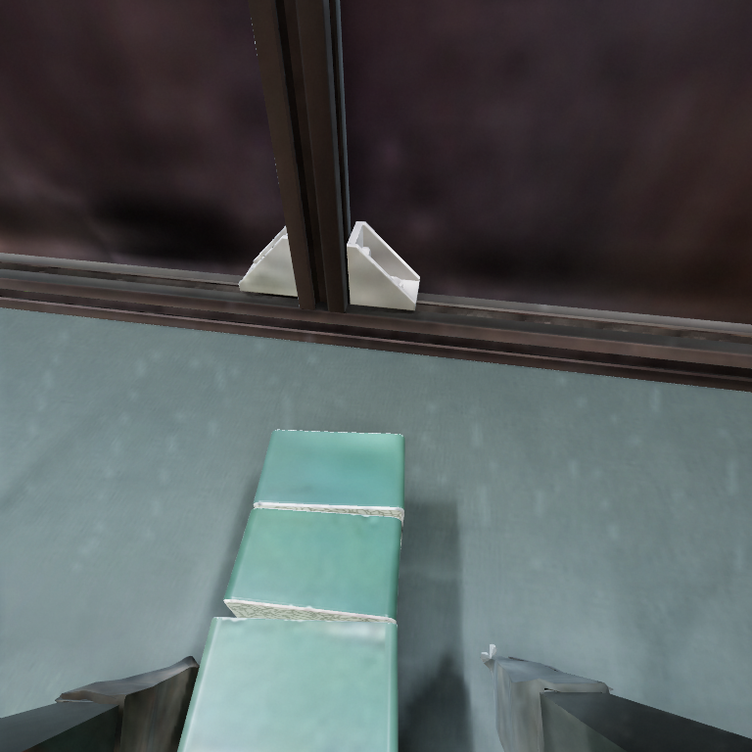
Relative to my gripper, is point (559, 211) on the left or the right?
Right
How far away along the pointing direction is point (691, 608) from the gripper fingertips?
About 2.2 cm
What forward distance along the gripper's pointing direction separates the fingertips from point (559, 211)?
About 5.7 cm
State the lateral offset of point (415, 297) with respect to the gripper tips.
Right: 2.4 cm
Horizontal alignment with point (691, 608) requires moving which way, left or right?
Right
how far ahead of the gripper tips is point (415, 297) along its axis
About 7.9 cm
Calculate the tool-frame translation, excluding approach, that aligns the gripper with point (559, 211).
Right: 7.5 cm, up: 12.9 cm
